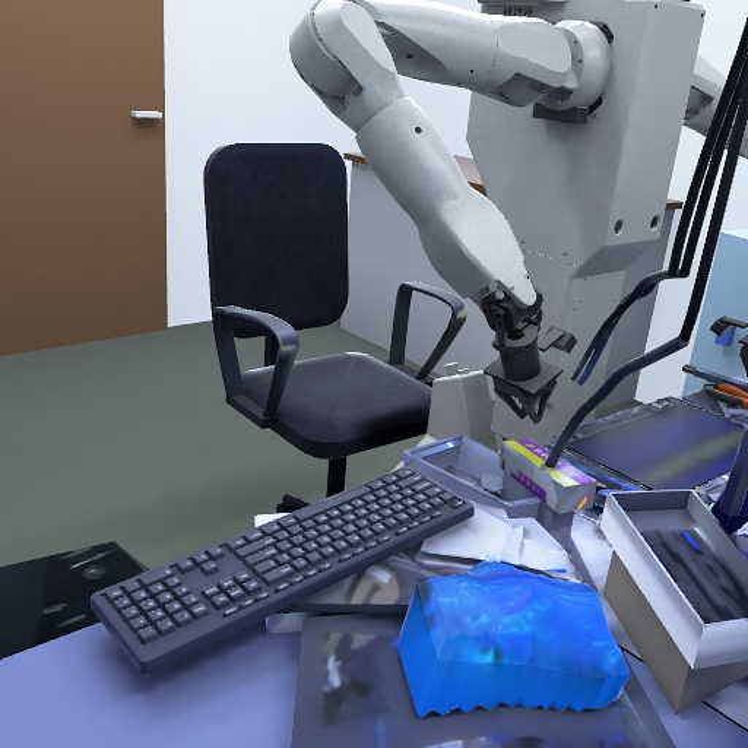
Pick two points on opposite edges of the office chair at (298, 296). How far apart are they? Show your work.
Physical size ≈ 84.9 cm
Edge pixels: (203, 183), (417, 436)
Size in the image = √((417 − 203)² + (436 − 183)²) = 331 px
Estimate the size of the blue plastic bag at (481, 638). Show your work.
Physical size ≈ 22.6 cm
Edge pixels: (398, 642), (610, 632)
Size in the image = √((610 − 398)² + (642 − 632)²) = 212 px
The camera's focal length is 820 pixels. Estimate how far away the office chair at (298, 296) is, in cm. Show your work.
Distance from the camera = focal length × physical size ÷ size in the image = 820 × 84.9 ÷ 331 = 210.3 cm
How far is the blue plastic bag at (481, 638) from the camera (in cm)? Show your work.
Distance from the camera = focal length × physical size ÷ size in the image = 820 × 22.6 ÷ 212 = 87.4 cm
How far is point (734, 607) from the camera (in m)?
0.86
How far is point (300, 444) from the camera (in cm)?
193.1
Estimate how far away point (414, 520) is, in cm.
100.2
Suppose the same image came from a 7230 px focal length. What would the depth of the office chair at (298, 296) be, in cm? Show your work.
Distance from the camera = focal length × physical size ÷ size in the image = 7230 × 84.9 ÷ 331 = 1854.5 cm
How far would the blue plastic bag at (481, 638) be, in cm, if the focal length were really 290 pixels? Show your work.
Distance from the camera = focal length × physical size ÷ size in the image = 290 × 22.6 ÷ 212 = 30.9 cm
